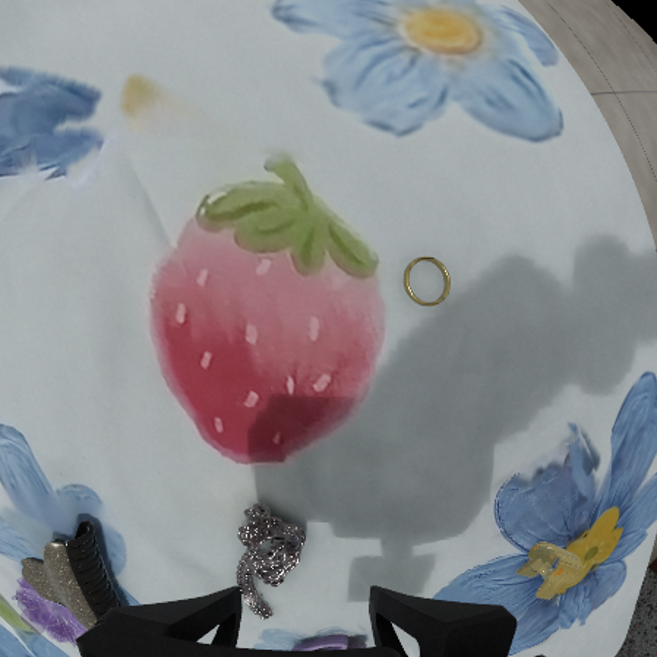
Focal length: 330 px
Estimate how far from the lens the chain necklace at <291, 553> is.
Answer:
13.9 cm
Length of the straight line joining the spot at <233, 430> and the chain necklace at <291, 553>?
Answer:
7.2 cm
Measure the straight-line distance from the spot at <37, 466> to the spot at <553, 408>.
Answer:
29.9 cm
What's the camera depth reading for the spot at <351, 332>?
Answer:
13.4 cm
